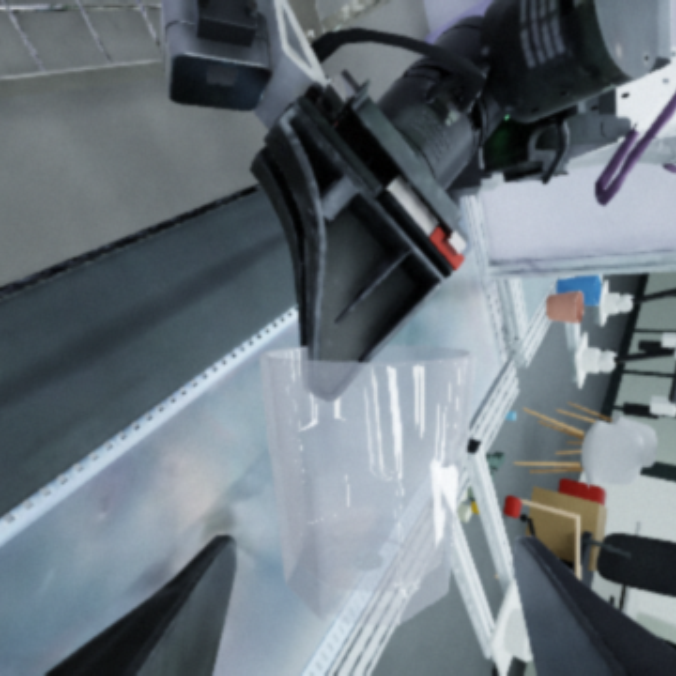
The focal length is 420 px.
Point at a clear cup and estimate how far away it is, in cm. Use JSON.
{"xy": [387, 483], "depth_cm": 13.4}
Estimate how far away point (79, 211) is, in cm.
28.9
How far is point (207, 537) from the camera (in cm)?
37.7
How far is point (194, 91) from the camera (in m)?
0.191
